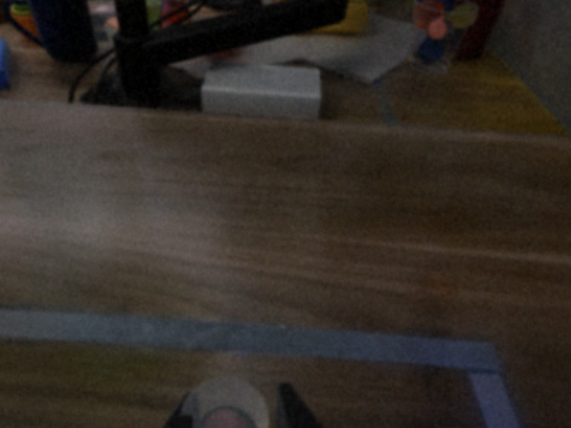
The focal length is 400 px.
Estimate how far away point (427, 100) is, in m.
0.567
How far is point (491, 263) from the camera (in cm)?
29.7
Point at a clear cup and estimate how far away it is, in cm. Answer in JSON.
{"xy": [429, 16], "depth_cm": 56.8}
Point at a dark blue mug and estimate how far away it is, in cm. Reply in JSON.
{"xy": [73, 26], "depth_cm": 57.2}
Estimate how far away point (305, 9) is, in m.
0.478
